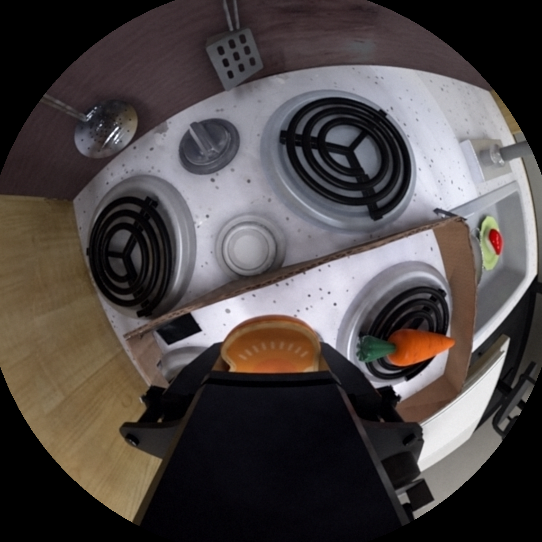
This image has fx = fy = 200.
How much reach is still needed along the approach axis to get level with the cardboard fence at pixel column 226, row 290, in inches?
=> Approximately 0.8 in
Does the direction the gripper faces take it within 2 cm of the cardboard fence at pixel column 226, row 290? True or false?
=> False
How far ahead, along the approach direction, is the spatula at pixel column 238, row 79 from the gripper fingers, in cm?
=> Approximately 1.0 cm
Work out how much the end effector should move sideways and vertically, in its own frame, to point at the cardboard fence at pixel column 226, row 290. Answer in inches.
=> 1.1 in to the left; 1.4 in up
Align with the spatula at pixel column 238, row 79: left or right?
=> Left
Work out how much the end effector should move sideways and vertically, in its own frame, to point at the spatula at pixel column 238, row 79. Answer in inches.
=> 0.9 in to the left; 7.6 in up
